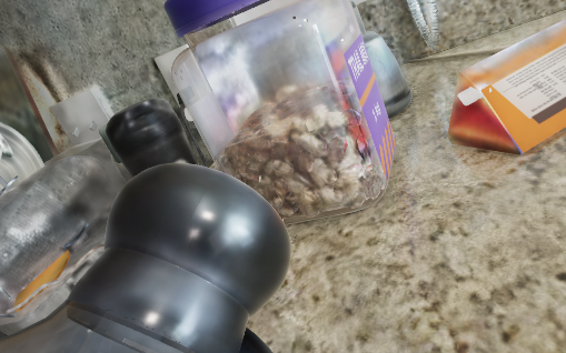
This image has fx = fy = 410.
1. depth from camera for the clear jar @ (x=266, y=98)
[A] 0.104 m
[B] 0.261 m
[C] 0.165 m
[B]
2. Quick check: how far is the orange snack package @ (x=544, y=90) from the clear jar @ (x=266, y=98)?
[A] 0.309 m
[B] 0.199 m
[B]
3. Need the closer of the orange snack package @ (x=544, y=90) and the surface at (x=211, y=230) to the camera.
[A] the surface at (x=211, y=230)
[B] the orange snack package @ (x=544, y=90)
[A]
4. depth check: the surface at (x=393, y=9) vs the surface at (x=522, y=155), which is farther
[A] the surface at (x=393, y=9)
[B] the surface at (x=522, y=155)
[A]
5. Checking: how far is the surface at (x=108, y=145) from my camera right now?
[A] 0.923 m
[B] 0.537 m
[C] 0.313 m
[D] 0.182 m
[B]
